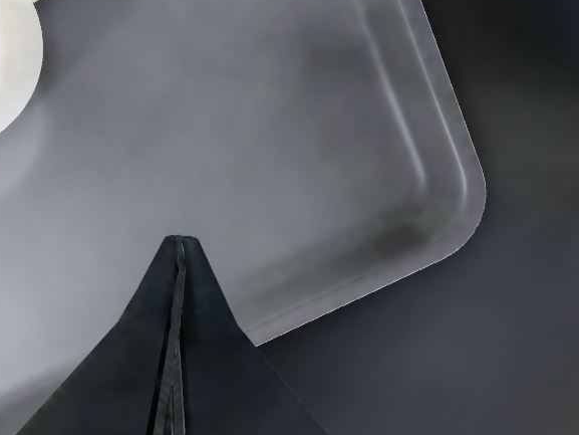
Q: Say the depth of point [454, 232]. [millimetres]
A: 206 mm.
Q: What's nearer the camera in this picture, point [338, 214] or point [413, 23]?
A: Point [413, 23].
Q: Estimate the distance from the camera to point [237, 116]. [millimetres]
A: 190 mm.
Q: How far apart are point [413, 23] and point [373, 113] in real space, point to point, in millimetres?
A: 39 mm.
Q: depth of point [373, 113]
[millimetres]
A: 203 mm.
Q: distance point [338, 214] and point [237, 116]
[millimetres]
A: 62 mm.
